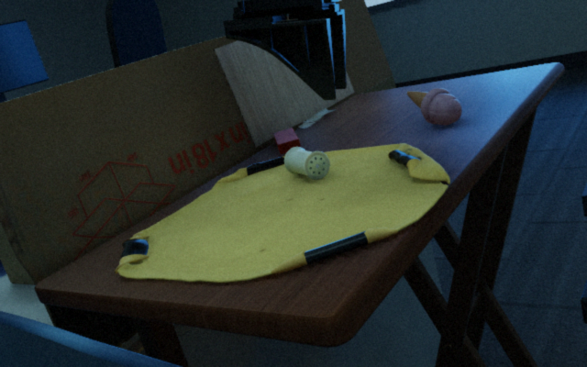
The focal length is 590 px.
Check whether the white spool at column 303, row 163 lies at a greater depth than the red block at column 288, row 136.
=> No
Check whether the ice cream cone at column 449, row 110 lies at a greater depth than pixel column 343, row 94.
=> No
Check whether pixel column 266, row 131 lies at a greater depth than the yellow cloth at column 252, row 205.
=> Yes
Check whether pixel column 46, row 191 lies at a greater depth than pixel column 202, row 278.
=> Yes
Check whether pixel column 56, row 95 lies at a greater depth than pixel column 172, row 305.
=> Yes
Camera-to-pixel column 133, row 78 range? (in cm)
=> Roughly 68.4 cm from the viewpoint.
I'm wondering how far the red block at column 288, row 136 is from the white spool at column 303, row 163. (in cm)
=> I'd say 19.9 cm.
